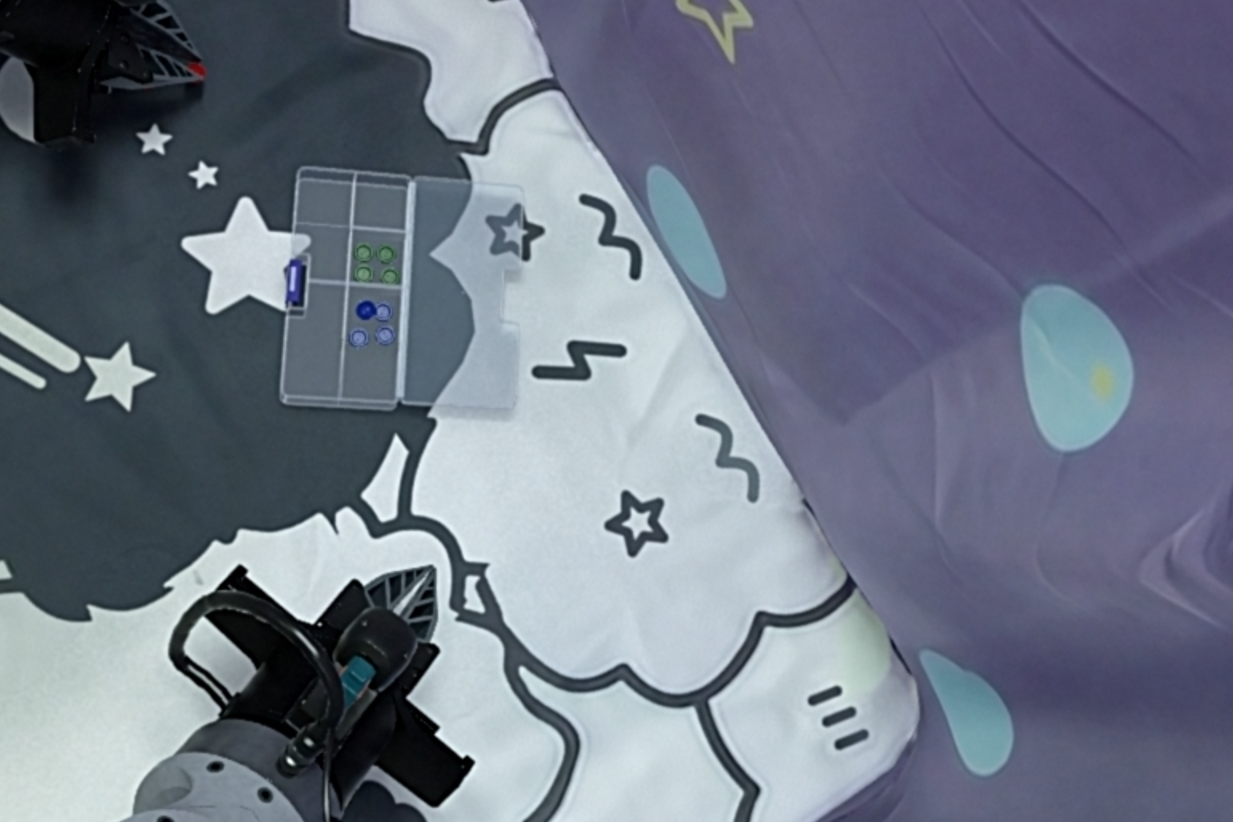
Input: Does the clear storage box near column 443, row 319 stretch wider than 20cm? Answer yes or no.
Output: No
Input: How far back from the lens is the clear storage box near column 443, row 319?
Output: 93.8cm
